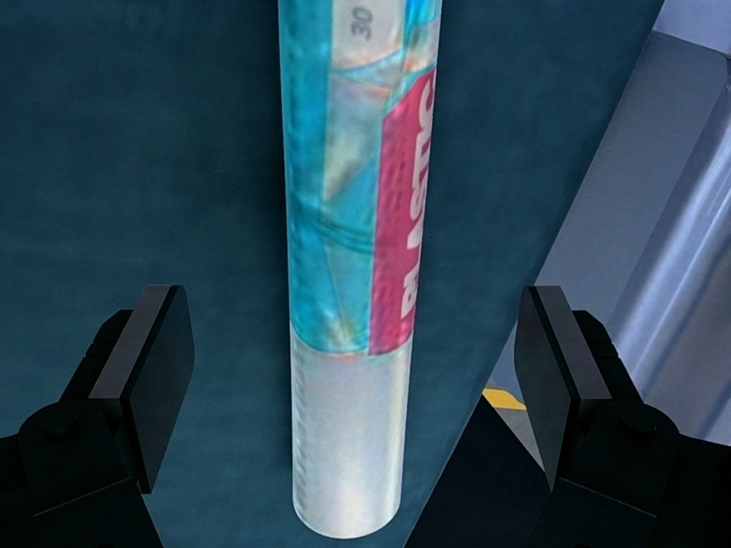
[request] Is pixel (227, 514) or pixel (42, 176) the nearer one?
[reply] pixel (42, 176)
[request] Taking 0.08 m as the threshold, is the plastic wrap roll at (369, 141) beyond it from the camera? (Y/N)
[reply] Y.
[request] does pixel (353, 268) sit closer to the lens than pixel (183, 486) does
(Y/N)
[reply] Y.
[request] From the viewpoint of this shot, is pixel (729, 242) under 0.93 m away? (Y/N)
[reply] Y.
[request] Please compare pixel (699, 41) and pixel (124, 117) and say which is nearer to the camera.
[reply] pixel (124, 117)
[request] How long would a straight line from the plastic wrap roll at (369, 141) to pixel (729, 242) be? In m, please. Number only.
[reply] 0.287
